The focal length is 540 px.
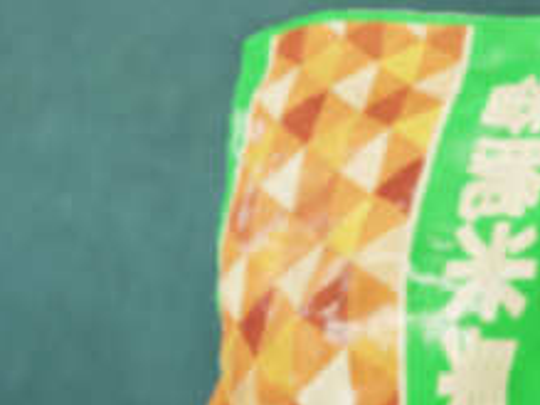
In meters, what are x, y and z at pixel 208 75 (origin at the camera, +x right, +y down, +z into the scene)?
(-0.015, -0.041, 0.197)

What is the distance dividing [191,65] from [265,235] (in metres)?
0.098

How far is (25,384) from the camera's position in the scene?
20.6 cm

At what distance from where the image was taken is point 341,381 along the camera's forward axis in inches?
3.74

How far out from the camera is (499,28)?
0.121 m

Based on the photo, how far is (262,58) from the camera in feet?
0.498

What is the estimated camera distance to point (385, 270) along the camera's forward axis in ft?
0.311

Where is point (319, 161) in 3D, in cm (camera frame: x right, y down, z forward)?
(1.2, -0.9, 11.8)

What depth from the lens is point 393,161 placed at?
107 millimetres

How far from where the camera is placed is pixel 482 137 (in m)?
0.103

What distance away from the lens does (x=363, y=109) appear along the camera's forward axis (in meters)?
0.121

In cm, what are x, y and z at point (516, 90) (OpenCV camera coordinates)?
(5.3, -2.5, 10.8)

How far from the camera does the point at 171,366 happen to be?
0.180 m
